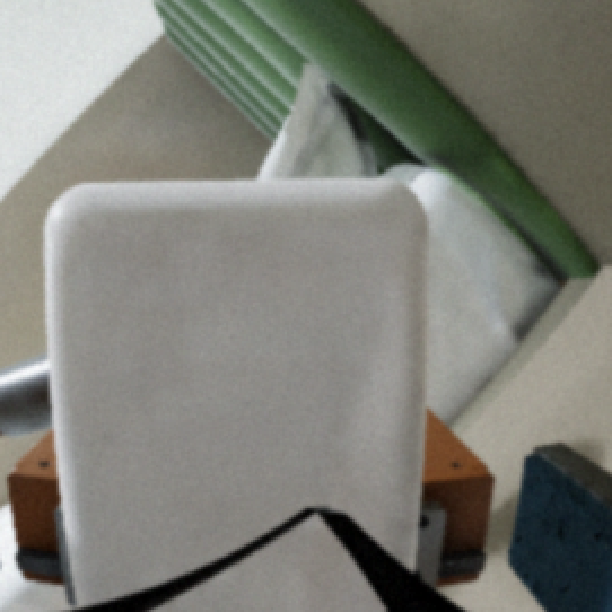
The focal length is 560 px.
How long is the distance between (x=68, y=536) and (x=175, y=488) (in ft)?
0.068

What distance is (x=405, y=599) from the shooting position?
1.7 centimetres

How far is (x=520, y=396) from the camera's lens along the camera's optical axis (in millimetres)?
515

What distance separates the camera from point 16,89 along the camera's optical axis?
1323mm

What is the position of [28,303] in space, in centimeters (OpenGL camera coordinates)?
(-74.5, -1.5, -139.7)

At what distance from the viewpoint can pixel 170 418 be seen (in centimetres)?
7.2

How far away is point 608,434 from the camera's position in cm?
37.7

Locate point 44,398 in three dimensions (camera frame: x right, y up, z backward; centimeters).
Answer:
(-18.4, -7.2, -37.1)

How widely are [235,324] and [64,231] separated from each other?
26mm

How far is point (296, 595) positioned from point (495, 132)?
20.15 inches

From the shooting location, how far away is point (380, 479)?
76mm

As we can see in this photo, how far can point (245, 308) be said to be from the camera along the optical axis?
0.233 feet

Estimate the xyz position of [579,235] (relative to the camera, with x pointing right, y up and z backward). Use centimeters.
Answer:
(28.8, 6.2, -54.3)

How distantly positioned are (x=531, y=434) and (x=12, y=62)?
5.037 feet

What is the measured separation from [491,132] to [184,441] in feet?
1.701

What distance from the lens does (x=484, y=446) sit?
1.649 feet

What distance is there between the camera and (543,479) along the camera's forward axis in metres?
0.082
